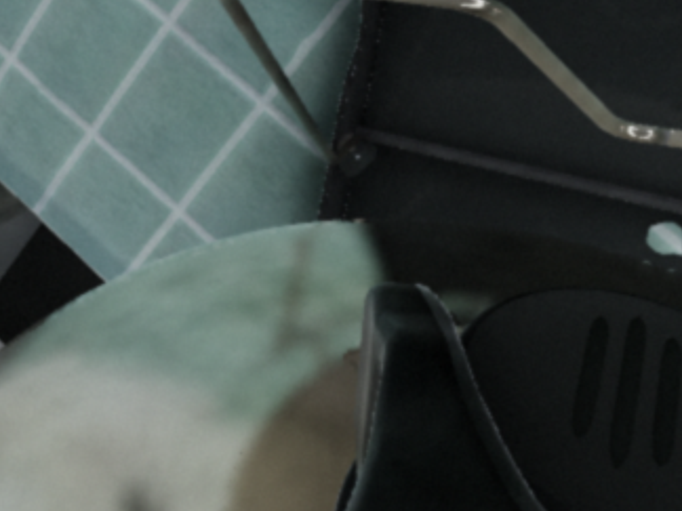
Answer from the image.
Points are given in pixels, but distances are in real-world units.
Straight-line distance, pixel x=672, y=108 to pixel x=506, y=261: 114 mm.
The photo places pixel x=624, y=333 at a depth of 116 mm.
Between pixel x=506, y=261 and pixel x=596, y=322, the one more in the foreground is pixel x=596, y=322.
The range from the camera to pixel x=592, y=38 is 275 mm.
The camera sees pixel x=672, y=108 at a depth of 276 mm.
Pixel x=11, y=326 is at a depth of 1272 mm.
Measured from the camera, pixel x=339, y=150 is 278 mm away.
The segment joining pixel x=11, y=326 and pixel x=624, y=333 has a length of 1249 mm.
